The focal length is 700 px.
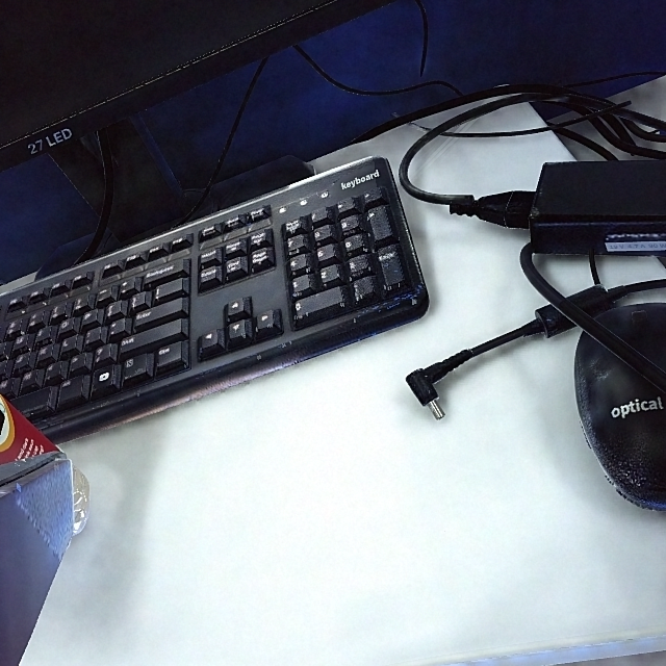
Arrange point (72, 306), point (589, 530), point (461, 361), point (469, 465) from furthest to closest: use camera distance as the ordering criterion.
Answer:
point (72, 306), point (461, 361), point (469, 465), point (589, 530)

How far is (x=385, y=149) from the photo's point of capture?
0.581m

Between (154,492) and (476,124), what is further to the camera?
(476,124)

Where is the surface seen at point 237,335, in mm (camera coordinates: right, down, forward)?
(-59, 2, 431)

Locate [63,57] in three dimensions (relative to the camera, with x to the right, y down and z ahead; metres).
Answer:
(-0.160, -0.164, 0.416)

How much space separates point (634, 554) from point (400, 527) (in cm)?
9.9

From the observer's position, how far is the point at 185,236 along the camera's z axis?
510 millimetres

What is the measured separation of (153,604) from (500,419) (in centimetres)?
19.1

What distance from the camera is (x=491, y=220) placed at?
42.4 centimetres

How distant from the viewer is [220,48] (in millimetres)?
421

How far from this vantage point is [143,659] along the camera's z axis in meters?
0.320

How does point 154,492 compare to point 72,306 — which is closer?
point 154,492

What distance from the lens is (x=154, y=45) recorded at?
0.416 m

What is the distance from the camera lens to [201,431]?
1.363 feet

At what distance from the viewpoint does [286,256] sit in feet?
1.513

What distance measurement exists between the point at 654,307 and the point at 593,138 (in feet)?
0.998

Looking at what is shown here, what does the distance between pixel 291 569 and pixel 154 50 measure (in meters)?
0.307
